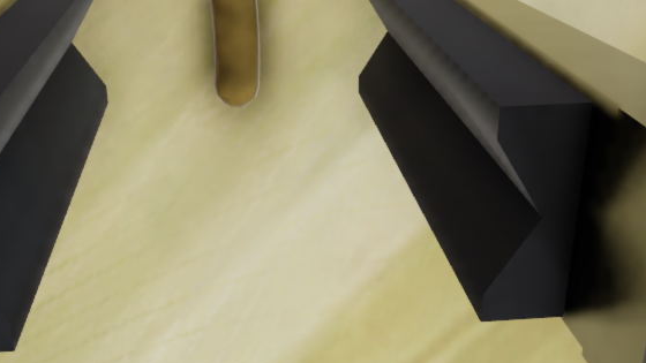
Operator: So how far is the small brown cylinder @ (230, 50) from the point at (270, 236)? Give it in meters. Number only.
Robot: 0.041
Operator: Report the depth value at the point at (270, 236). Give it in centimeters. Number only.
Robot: 16.7
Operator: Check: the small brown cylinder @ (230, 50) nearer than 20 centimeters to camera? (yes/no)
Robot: yes
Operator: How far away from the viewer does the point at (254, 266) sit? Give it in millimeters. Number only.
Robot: 169
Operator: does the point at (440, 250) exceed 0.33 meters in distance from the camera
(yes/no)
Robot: no
